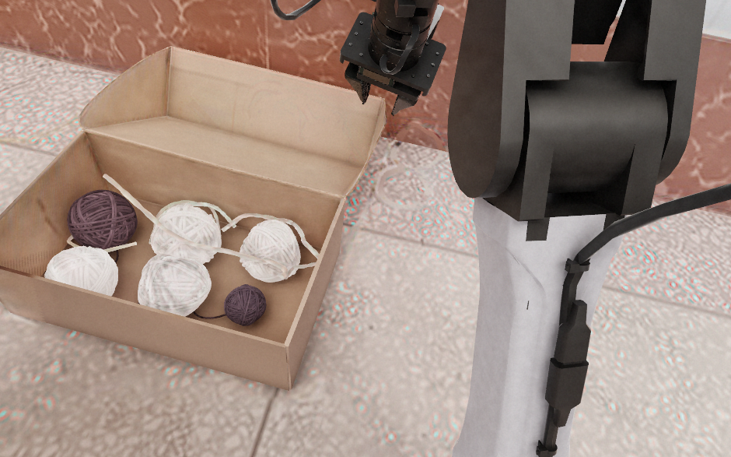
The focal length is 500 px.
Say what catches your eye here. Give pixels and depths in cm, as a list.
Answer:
- white yarn ball [269,260]: 56.3 cm

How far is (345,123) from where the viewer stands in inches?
29.37

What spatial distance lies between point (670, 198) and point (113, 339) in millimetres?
808

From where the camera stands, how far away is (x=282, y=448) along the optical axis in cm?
50.3

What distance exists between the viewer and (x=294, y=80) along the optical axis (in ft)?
2.422

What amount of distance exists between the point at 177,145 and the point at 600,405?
0.592 meters

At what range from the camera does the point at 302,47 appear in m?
0.728

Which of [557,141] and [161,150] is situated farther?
[161,150]

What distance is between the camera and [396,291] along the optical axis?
0.634 metres

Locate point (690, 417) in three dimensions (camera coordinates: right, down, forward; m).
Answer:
(0.373, 0.217, 0.570)

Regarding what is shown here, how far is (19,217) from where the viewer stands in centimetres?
53.5

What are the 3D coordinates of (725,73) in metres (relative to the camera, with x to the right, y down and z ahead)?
(0.452, -0.194, 0.627)

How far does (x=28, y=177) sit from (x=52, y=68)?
24.8 cm

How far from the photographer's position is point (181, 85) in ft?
2.511

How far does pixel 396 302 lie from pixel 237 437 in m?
0.237

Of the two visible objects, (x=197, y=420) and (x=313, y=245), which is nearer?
(x=197, y=420)

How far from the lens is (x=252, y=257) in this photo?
1.855 ft
